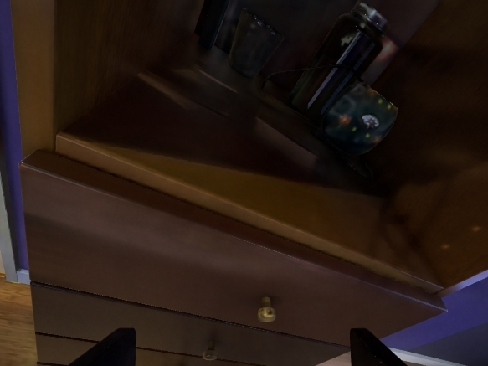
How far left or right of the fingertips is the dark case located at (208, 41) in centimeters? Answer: 7.4 cm to the left
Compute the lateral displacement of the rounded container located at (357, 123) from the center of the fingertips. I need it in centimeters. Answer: 15.0 cm to the right
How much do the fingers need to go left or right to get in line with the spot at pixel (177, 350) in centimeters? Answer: 9.5 cm to the left
